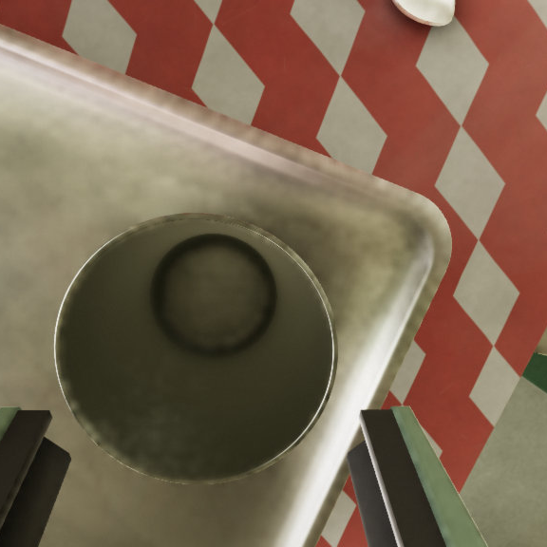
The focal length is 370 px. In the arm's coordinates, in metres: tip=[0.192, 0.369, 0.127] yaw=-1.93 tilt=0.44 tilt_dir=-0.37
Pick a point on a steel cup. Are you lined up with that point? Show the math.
Steel cup: pixel (184, 363)
Where the gripper would land: (219, 331)
Error right in the image ≈ -0.013 m
Error up in the image ≈ -0.008 m
Image right, in the arm's axes = (cos(yaw), sin(yaw)) = (cos(-1.93), sin(-1.93)) = (-0.352, -0.936)
Image up, in the arm's axes = (-sin(yaw), cos(yaw)) = (0.936, -0.352)
Move = error right · image right + error up · image up = -0.013 · (-0.352, -0.936) + (-0.008) · (0.936, -0.352) = (-0.003, 0.015) m
New position = tip + move = (0.192, 0.369) + (-0.003, 0.015) = (0.189, 0.384) m
Distance to move = √((-0.003)² + 0.015²) = 0.015 m
Lined up (within 0.02 m)? 0.015 < 0.02, so yes
